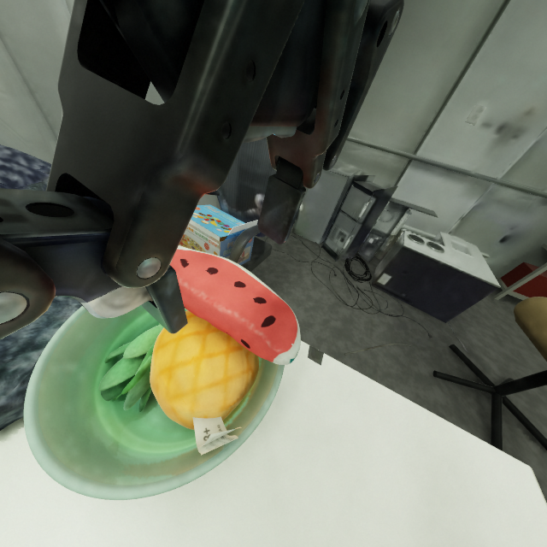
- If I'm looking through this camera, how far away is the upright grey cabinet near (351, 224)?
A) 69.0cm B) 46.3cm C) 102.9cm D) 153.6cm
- D)
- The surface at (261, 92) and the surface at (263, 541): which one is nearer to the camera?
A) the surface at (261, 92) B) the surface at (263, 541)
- A)
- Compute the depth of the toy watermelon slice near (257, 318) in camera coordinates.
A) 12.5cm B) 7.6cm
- A)
